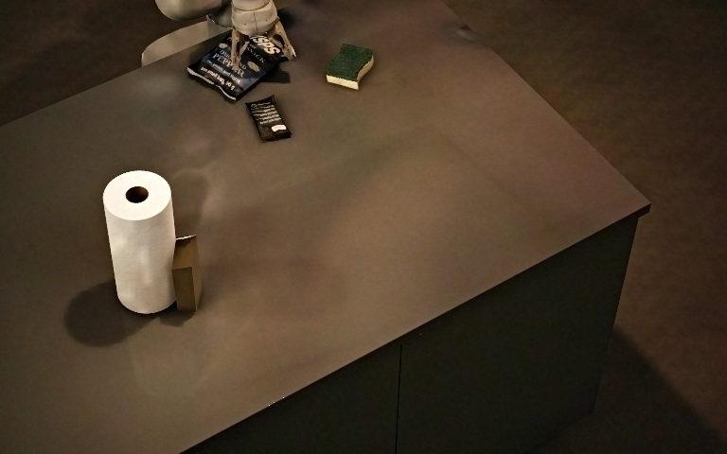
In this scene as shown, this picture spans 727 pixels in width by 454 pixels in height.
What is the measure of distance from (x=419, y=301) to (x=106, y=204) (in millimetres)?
635

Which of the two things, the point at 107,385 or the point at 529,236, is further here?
the point at 529,236

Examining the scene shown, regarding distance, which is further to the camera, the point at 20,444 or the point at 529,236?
the point at 529,236

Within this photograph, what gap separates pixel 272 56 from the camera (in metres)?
3.297

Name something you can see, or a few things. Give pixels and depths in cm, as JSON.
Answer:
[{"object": "snack bar", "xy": [271, 115], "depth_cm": 319.0}]

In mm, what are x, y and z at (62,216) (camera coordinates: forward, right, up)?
(3020, -607, 22)

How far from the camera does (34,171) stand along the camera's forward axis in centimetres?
309.8

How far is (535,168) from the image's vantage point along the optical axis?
3120mm

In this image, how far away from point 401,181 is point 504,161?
0.731 ft

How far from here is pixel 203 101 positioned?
323.6cm

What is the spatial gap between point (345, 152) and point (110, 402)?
759 mm

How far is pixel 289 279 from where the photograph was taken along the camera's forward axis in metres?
2.921

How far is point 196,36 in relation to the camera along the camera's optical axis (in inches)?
165.79

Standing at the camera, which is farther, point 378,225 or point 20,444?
point 378,225

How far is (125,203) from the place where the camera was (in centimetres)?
267.4

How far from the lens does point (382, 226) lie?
9.882 ft

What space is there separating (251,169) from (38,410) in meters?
0.697

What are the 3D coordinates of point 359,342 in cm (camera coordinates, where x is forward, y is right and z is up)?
(282.4, -0.8, -21.9)
